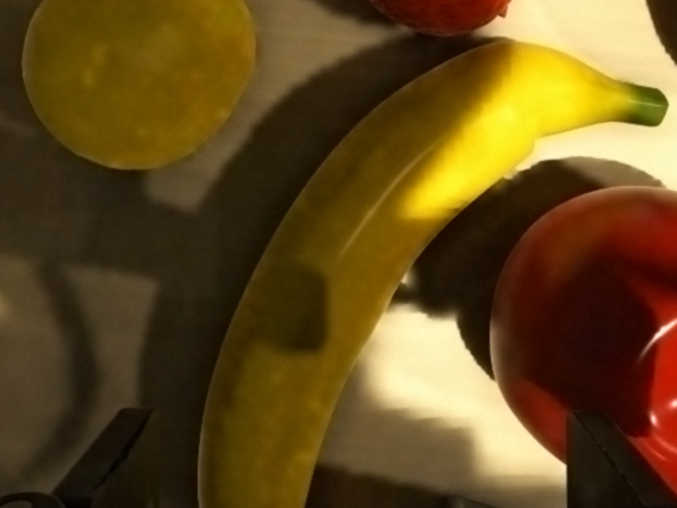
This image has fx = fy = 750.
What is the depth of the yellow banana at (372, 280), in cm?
19.6
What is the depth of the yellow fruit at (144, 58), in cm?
17.2
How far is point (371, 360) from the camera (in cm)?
22.6
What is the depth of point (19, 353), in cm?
22.4
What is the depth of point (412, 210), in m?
0.189
